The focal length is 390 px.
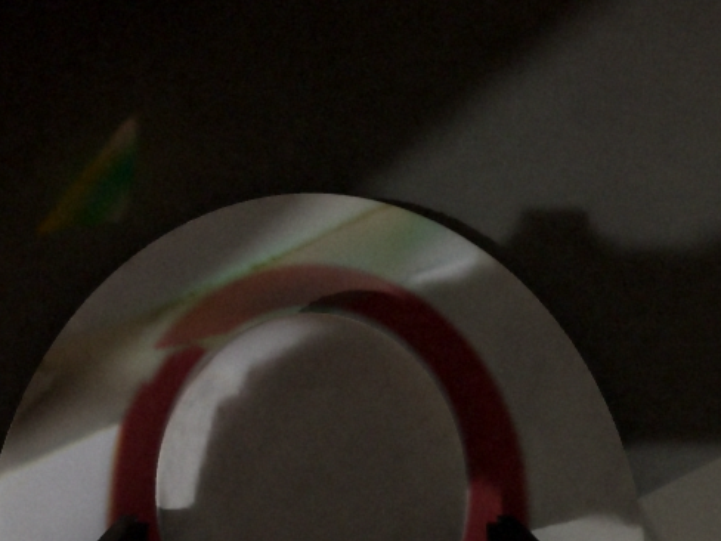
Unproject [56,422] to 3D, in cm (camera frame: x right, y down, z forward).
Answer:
(-8.7, 4.3, 10.2)

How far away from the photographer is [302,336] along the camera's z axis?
0.093m

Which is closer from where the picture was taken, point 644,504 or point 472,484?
point 472,484

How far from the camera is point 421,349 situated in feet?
0.451

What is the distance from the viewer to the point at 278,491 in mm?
79

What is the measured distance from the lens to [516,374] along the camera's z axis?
12.7cm

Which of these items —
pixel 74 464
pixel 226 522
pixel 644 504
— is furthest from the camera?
pixel 644 504

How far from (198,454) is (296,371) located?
0.085 ft

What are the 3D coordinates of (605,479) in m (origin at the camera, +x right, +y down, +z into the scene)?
(0.063, 0.055, 0.117)

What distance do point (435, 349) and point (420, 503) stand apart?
0.188 feet

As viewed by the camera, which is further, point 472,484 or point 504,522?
point 472,484

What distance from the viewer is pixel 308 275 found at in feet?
0.439

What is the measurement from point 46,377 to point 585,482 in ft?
0.502

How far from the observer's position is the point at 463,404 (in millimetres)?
131

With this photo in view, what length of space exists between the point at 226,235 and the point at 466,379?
9.1cm

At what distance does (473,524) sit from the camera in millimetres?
121

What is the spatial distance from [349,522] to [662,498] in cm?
14.1

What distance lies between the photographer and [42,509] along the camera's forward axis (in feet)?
0.313

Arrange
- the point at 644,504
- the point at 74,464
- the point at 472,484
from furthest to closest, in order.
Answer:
1. the point at 644,504
2. the point at 472,484
3. the point at 74,464

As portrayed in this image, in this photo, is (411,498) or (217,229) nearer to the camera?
(411,498)

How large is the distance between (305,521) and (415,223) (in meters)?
0.094

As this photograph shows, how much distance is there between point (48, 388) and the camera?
0.104m

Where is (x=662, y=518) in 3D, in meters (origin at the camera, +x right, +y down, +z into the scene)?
(0.104, 0.087, 0.160)
